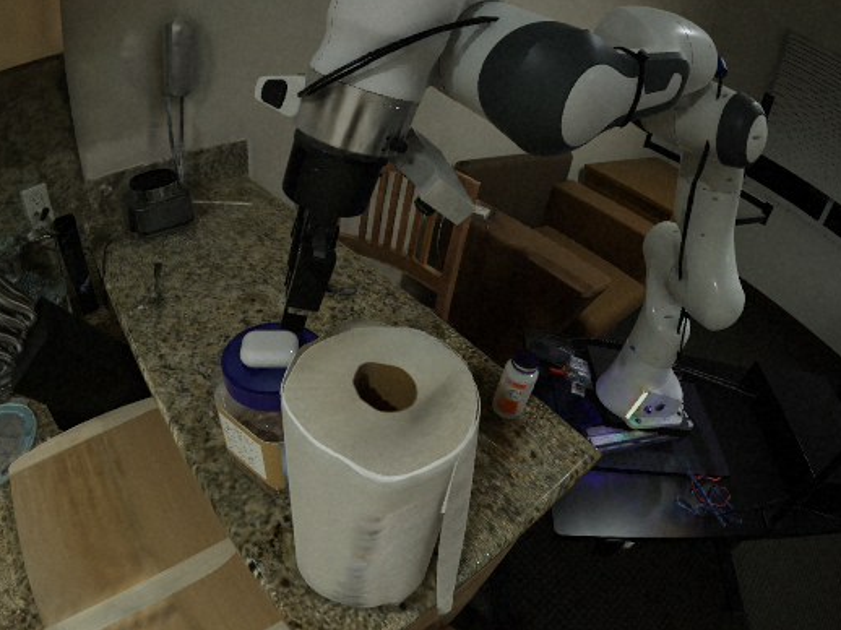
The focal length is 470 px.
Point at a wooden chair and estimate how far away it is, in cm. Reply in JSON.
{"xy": [442, 289], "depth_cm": 135.4}
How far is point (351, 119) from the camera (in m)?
0.29
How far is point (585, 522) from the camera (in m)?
0.81
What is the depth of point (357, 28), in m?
0.25
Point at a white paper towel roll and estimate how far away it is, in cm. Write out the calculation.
Pixel: (362, 387)
Edges: (285, 454), (472, 475)
Apparent span = √((472 - 285)² + (475 - 454)²) = 188 px
True span ≈ 13.2 cm
Depth = focal length · true span / apparent span = 470 · 13.2 / 188 = 33.0 cm
